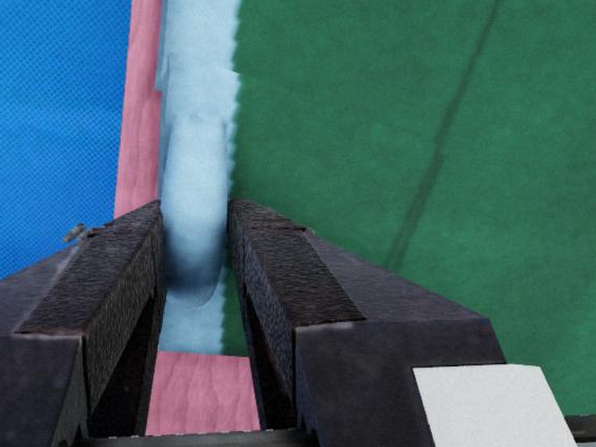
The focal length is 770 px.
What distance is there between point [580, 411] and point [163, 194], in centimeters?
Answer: ~13.6 centimeters
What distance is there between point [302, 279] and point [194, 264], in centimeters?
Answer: ~4.7 centimeters
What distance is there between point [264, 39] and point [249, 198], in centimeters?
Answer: ~3.5 centimeters
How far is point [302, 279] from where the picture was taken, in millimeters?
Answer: ~108 millimeters
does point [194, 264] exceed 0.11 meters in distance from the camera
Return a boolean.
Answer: True
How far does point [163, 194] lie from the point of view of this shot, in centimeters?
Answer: ~15.0 centimeters
